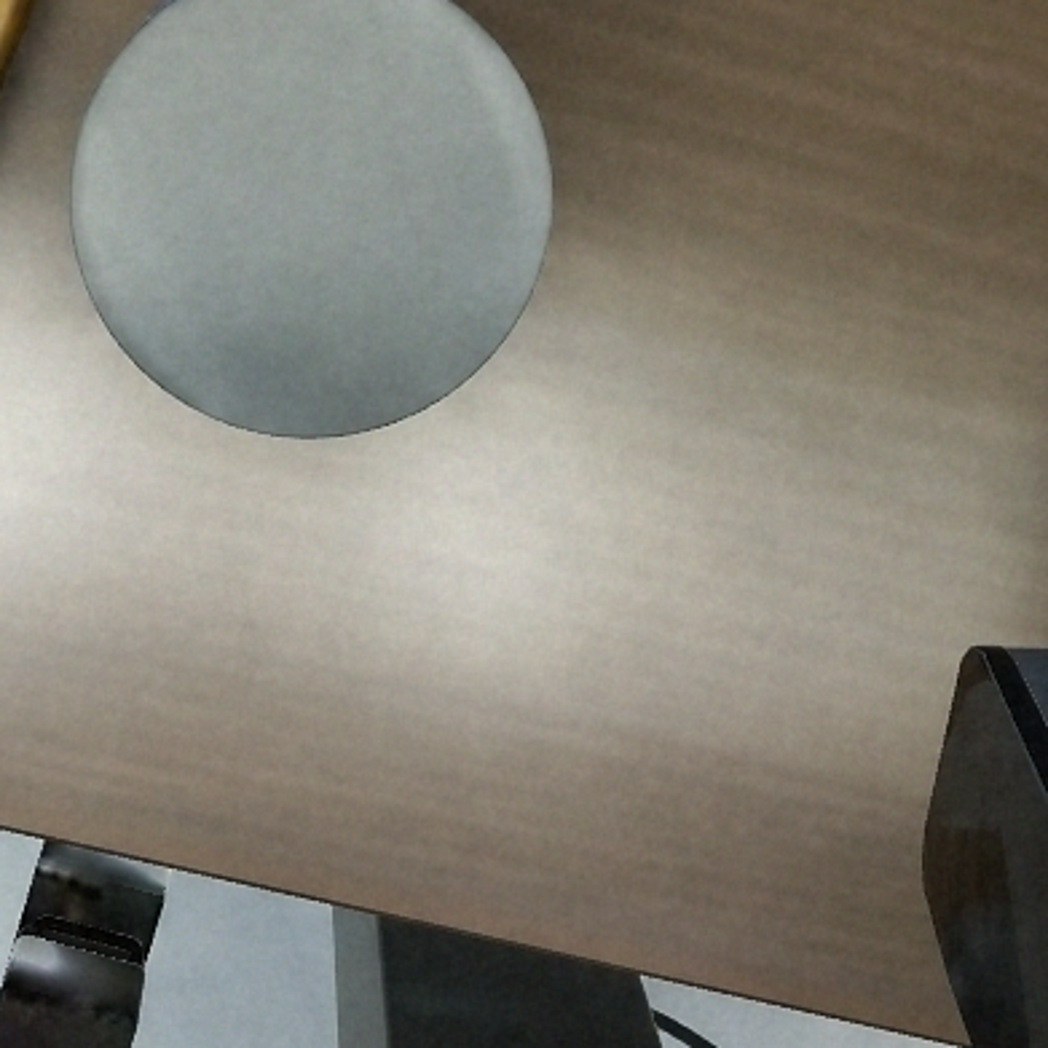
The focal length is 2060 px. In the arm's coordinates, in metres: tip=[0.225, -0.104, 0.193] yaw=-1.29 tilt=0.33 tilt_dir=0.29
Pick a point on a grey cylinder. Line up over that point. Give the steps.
Grey cylinder: pixel (333, 264)
Where the gripper would land: (303, 346)
Error right in the picture ≈ 0.002 m
Error up in the picture ≈ 0.021 m
Picture right, in the arm's axes = (cos(yaw), sin(yaw)) = (cos(-1.29), sin(-1.29)) = (0.277, -0.961)
Picture up, in the arm's axes = (-sin(yaw), cos(yaw)) = (0.961, 0.277)
Move = error right * picture right + error up * picture up = 0.002 * (0.277, -0.961) + 0.021 * (0.961, 0.277) = (0.021, 0.004) m
Goal = tip + move = (0.225, -0.104) + (0.021, 0.004) = (0.246, -0.100) m
Distance to move = sqrt(0.021^2 + 0.004^2) = 0.021 m
Already lined up (within 0.02 m)? 0.021 >= 0.02, so no
